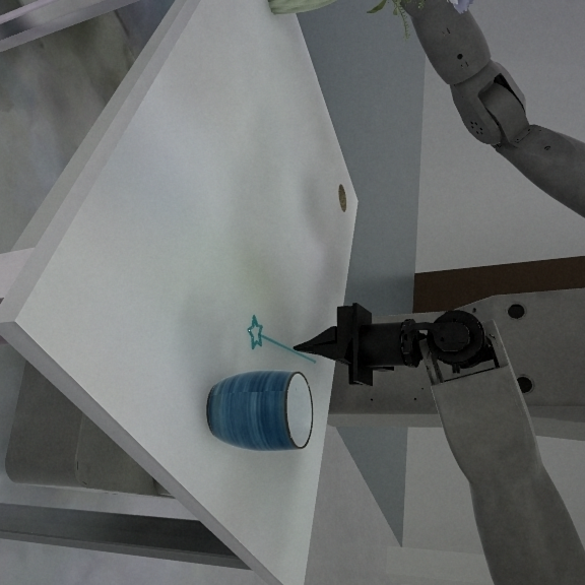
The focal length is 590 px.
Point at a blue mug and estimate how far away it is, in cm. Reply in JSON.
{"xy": [237, 418], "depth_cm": 57.4}
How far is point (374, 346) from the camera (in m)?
0.753
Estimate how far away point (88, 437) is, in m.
1.203
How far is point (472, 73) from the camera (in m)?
1.150
